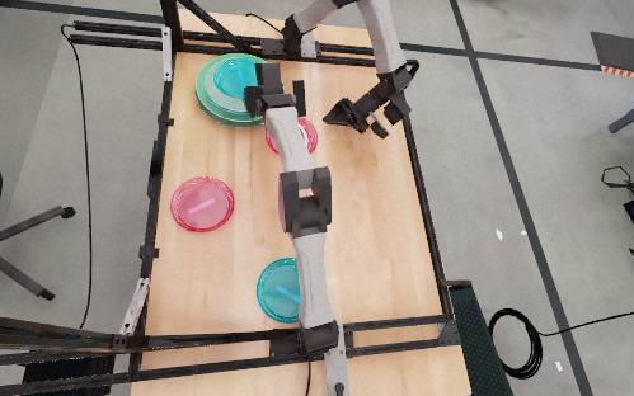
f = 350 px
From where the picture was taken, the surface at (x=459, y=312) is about 120.7 centimetres away.
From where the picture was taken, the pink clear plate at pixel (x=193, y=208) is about 91.8 centimetres away.
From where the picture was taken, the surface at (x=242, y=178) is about 97.8 centimetres away.
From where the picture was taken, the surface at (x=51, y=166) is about 174.0 centimetres away.
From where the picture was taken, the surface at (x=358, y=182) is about 103.8 centimetres away.
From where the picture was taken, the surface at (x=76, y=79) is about 196.0 centimetres away.
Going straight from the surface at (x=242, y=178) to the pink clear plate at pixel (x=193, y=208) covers 15.1 centimetres.
